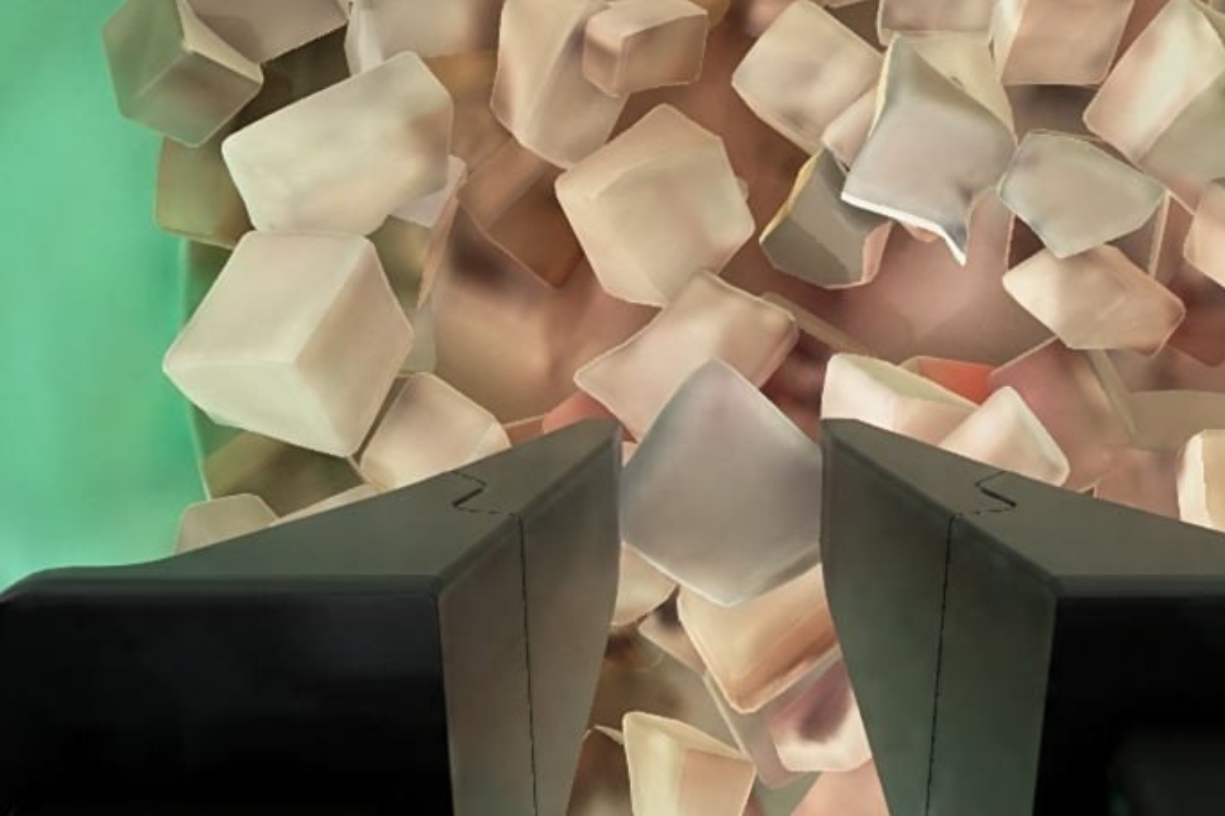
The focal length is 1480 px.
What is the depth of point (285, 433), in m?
0.223
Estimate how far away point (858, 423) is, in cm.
15.3
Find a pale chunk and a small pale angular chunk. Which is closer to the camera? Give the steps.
Pale chunk: pixel (704, 512), depth ≈ 15.2 cm
Small pale angular chunk: pixel (1102, 199), depth ≈ 20.9 cm
Compare the depths: 15.2 < 20.9
Closer to the camera: pale chunk
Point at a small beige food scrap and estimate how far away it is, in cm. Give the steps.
Location: (828, 253)
Opposite edges: (788, 199), (880, 254)
Size in pixels = √((880 − 788)² + (254 − 199)²) = 107 px
Physical size ≈ 1.7 cm
Depth = focal length × physical size / size in pixels = 1480 × 1.7 / 107 = 23.5 cm
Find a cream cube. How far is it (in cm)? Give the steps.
Location: (317, 330)
Opposite edges: (248, 429), (346, 234)
Size in pixels = √((346 − 248)² + (429 − 234)²) = 218 px
Physical size ≈ 3.3 cm
Depth = focal length × physical size / size in pixels = 1480 × 3.3 / 218 = 22.4 cm
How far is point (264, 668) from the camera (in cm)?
8.7
